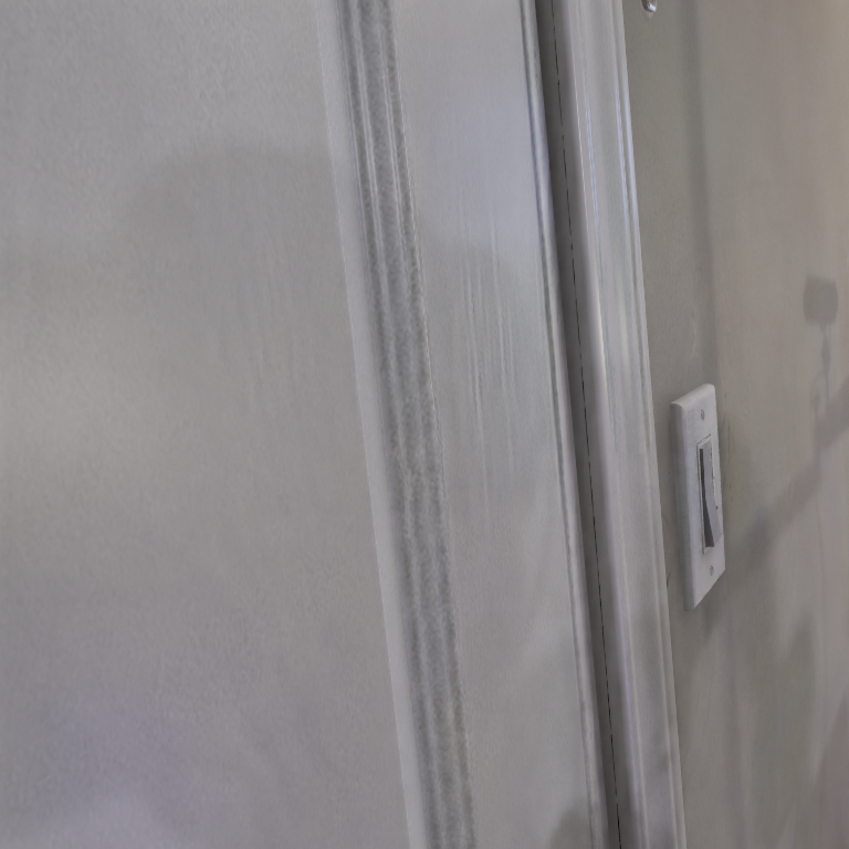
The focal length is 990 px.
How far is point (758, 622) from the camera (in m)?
0.754
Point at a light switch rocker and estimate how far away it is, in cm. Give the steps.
Position in the image: (710, 504)
Edge pixels: (702, 445), (714, 545)
Span in pixels = sqrt((714 - 702)^2 + (545 - 445)^2) = 101 px
Real span: about 6.1 cm
Distance = focal length * real span / span in pixels = 990 * 6.1 / 101 = 59.8 cm
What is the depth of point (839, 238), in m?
1.106
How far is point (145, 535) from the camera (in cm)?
23.7
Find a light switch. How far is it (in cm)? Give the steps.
Position in the image: (704, 567)
Edge pixels: (691, 391), (704, 595)
Span in pixels = sqrt((704 - 691)^2 + (595 - 391)^2) = 204 px
Real span: about 12.3 cm
Distance = focal length * real span / span in pixels = 990 * 12.3 / 204 = 59.7 cm
